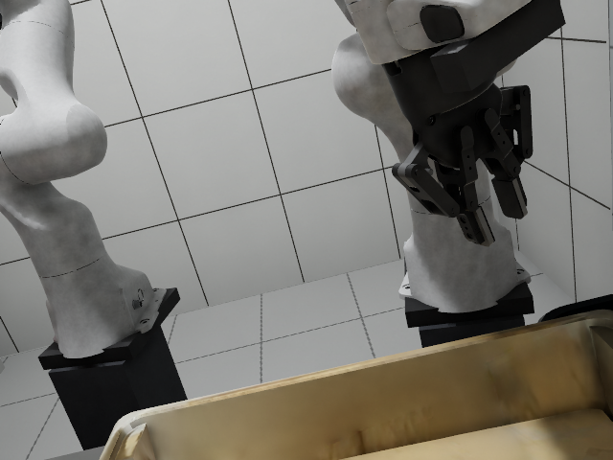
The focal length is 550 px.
**Check whether the distance from the camera to point (411, 158) exceeds 90cm. Return JSON.**
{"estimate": false}

**Could you figure out which of point (261, 455) and point (48, 65) is farther away? Return JSON.**
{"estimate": "point (48, 65)"}

**From where the camera stands, is point (77, 263) or point (176, 374) closer? Return JSON.**
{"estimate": "point (77, 263)"}

**I need to know: is point (272, 5) nearer the camera than point (503, 202) is? Return JSON.**
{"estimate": false}

